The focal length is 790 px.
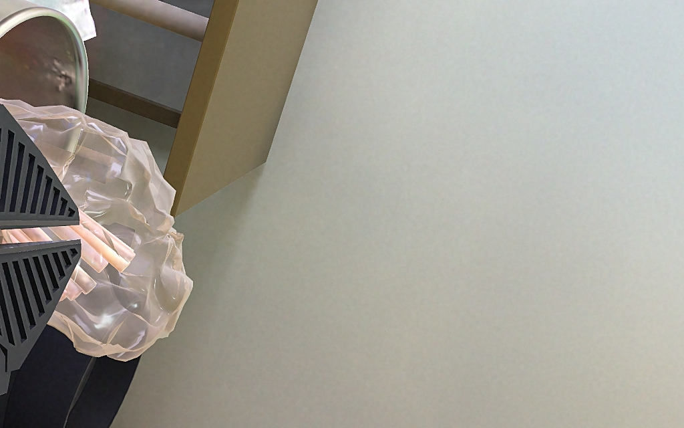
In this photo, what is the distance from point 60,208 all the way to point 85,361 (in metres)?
1.229

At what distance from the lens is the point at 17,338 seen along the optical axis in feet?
0.550

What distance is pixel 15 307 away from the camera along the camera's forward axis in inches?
6.66

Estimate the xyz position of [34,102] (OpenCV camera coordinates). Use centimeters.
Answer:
(-13.3, -4.8, 34.5)

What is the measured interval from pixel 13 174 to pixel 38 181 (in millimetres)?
13

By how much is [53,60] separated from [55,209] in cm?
16.4

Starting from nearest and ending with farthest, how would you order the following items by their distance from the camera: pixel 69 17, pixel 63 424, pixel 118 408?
1. pixel 69 17
2. pixel 63 424
3. pixel 118 408

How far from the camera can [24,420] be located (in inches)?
53.04

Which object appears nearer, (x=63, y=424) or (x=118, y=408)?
(x=63, y=424)

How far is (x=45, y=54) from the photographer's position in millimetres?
331

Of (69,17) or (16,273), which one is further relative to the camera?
(69,17)

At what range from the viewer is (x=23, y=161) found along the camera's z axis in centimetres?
17.5

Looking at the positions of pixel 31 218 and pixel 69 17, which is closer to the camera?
pixel 31 218

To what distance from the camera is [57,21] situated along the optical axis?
305mm

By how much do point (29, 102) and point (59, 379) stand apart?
1.096 metres

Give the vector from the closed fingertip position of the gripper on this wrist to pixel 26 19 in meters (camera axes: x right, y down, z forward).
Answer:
(-0.028, -0.072, 0.070)

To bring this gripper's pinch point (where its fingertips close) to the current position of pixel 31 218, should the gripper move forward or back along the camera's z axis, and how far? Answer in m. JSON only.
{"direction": "back", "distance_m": 0.026}

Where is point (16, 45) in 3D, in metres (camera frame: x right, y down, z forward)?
(-0.136, -0.070, 0.333)

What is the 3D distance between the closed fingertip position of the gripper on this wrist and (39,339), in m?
1.258

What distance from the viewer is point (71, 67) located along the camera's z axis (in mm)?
332

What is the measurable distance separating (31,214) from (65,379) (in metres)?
1.253

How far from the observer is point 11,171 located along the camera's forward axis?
0.169 meters

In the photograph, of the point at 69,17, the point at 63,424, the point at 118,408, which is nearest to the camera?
the point at 69,17

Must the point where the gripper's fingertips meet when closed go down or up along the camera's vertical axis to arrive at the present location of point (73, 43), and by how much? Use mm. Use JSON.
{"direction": "up", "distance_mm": 74}

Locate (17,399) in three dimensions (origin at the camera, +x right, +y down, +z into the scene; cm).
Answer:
(-55.0, 31.4, 134.5)

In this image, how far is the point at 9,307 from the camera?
0.542 feet

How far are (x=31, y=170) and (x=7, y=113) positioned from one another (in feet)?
0.051
